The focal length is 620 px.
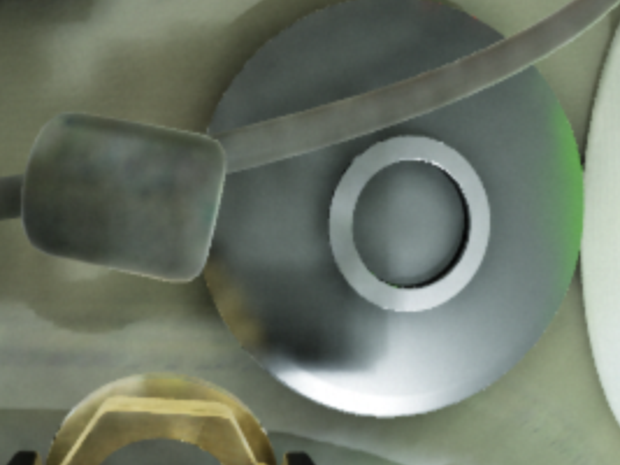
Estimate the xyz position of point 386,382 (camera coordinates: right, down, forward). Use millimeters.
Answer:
(22, 40, 166)

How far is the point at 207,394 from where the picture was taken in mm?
108

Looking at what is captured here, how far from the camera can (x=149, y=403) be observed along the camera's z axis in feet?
0.336

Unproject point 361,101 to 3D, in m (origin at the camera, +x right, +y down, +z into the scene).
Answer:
(0.008, -0.019, 0.087)

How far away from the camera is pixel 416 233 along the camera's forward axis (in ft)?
0.531

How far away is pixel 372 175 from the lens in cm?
15.3

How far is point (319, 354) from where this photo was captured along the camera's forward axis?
0.526 ft

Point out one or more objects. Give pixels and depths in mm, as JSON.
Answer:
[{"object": "silver metal washer", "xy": [347, 191], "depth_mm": 152}, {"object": "grey cable", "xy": [105, 203], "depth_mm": 69}, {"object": "brass locking nut", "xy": [105, 417], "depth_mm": 97}]

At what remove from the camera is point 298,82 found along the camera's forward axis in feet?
0.494

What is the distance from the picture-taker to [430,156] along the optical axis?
156 mm

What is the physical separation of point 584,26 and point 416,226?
0.073 m

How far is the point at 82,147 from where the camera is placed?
70mm

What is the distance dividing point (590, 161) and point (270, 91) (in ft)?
0.354
